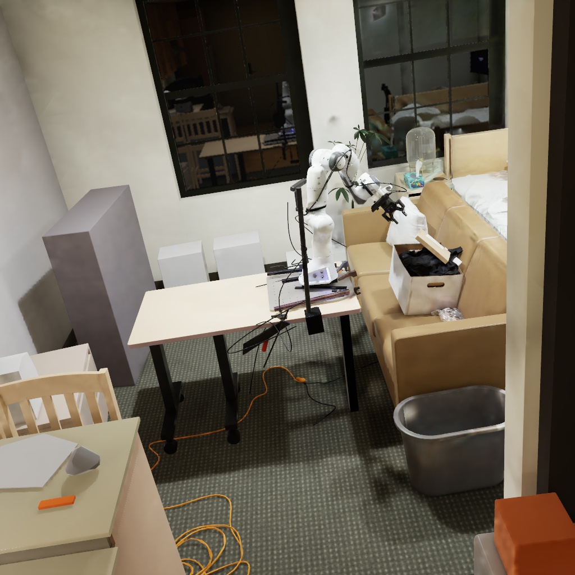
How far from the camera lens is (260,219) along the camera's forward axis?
5.310 m

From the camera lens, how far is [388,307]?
3.755 metres

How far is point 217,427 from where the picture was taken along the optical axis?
366.5 cm

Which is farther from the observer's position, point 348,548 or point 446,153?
point 446,153

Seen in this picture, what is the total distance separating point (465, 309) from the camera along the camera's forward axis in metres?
3.435

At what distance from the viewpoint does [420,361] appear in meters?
2.994

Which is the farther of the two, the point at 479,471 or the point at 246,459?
the point at 246,459

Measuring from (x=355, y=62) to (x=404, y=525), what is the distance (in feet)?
11.408

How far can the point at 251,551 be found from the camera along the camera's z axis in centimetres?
282.1

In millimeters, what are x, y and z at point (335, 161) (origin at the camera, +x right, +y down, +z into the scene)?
(246, -646, 3121)

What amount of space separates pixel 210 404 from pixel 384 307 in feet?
4.130

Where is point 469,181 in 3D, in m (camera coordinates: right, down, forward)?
(1.509, -0.881, 5.046)

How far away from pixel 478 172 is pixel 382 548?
11.300 feet

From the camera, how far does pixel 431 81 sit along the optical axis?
5007mm

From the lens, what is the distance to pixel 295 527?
290.9 centimetres

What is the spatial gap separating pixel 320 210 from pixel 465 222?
40.40 inches

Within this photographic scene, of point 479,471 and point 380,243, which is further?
point 380,243
